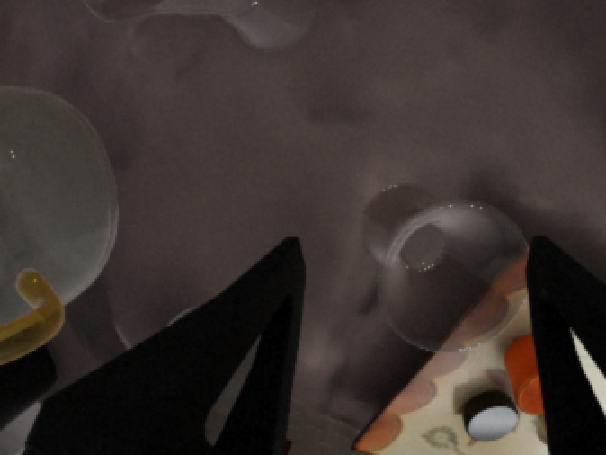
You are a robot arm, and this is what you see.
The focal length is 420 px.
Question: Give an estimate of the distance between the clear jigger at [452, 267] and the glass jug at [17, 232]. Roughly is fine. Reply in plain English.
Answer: The distance separating the clear jigger at [452, 267] and the glass jug at [17, 232] is roughly 18 cm.

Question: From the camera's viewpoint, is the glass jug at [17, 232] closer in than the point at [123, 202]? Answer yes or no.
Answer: Yes

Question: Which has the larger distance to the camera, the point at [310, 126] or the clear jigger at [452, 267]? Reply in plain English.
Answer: When the point at [310, 126] and the clear jigger at [452, 267] are compared by camera distance, the farther is the point at [310, 126].

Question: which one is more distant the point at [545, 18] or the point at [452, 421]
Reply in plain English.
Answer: Of the point at [545, 18] and the point at [452, 421], the camera is farther from the point at [452, 421].

